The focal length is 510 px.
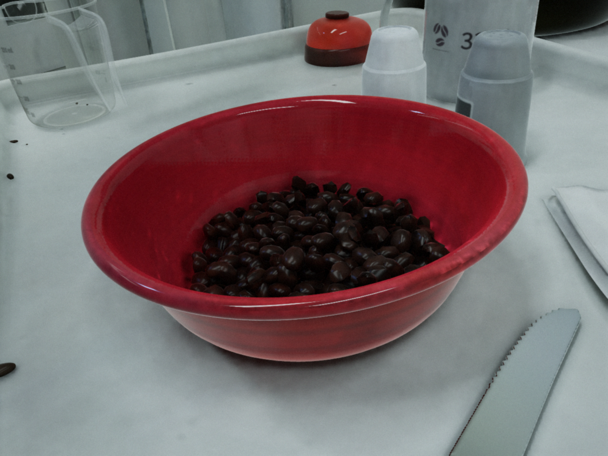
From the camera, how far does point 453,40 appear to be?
36.5cm

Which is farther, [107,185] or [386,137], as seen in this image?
[386,137]

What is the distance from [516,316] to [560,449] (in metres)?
0.056

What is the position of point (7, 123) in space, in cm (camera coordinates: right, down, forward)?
(-24.2, -8.5, 41.8)

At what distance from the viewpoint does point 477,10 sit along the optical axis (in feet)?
1.141

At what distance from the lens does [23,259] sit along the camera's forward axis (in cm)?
25.5

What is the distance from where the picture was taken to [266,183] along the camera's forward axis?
0.267m

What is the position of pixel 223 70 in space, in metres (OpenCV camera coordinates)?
(-0.081, -0.158, 0.513)

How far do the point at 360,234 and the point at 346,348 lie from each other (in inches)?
2.59

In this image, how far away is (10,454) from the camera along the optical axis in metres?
0.162

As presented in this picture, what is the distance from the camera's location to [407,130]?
0.242 metres

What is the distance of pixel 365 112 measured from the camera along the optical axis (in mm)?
253

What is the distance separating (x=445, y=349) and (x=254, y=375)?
69 millimetres

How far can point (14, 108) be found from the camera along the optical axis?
45.2 centimetres

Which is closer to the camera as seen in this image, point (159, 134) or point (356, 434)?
point (356, 434)

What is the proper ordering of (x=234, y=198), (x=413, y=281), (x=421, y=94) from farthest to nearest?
(x=421, y=94) → (x=234, y=198) → (x=413, y=281)

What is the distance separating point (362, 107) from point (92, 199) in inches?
5.29
